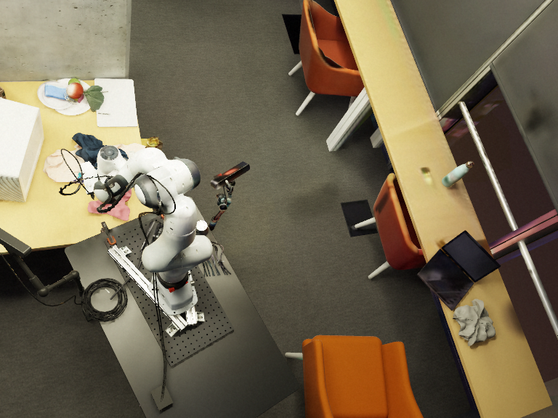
Taking depth into account, the white board at 122,115 and the crumpled grey sheet at 479,324 are 2.19 m apart.
Taking depth into account, the spot at 196,281 and the laptop at 484,264 are 1.57 m apart.
Taking depth into account, the spot at 261,289 and the spot at 342,308 are 0.56 m apart.
Taking depth into account, the spot at 255,183 and the spot at 399,104 are 1.11 m apart.
Taking depth into account, the spot at 26,89 and the spot at 324,291 are 2.13 m apart.
